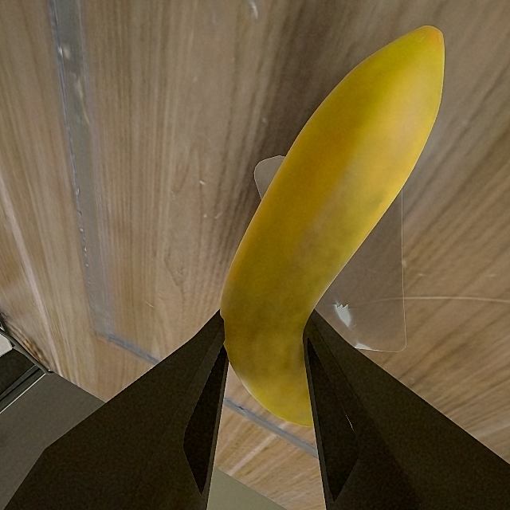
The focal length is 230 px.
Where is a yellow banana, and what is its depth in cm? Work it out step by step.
Pixel: (283, 280)
Endpoints: (252, 395), (393, 41)
Span in the image = sqrt((393 - 252)^2 + (395 - 41)^2) = 381 px
True span: about 11.7 cm
Distance = focal length * true span / span in the image = 230 * 11.7 / 381 = 7.1 cm
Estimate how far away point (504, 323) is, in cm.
12.7
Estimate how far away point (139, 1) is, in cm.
11.0
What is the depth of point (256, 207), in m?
0.141
